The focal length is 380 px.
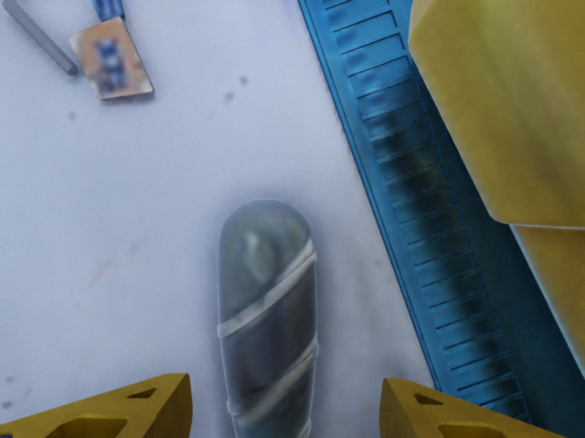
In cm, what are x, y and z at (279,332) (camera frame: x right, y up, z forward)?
(-0.3, -2.6, 8.8)

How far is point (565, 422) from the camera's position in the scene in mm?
112

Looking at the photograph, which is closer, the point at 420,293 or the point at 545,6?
the point at 545,6

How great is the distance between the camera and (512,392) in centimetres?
11.1

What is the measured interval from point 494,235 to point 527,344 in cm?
3.4

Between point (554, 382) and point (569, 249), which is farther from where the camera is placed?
point (554, 382)

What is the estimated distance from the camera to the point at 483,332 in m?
0.111

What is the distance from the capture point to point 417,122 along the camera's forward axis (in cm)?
10.6

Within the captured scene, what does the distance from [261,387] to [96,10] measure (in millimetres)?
109

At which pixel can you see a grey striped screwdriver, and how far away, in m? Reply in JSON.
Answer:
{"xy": [261, 239], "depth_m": 0.087}

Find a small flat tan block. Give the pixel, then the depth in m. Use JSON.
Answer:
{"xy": [123, 78], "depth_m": 0.106}

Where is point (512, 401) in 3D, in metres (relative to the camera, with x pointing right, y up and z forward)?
(0.065, -0.054, 0.112)

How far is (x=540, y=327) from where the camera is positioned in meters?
0.111

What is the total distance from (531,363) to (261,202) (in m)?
0.092

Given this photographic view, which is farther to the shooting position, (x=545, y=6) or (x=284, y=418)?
(x=284, y=418)

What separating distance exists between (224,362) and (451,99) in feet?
0.257

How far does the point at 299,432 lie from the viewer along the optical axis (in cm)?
9.5

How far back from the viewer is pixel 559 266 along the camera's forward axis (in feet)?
0.216

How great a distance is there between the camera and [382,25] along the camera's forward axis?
106 millimetres
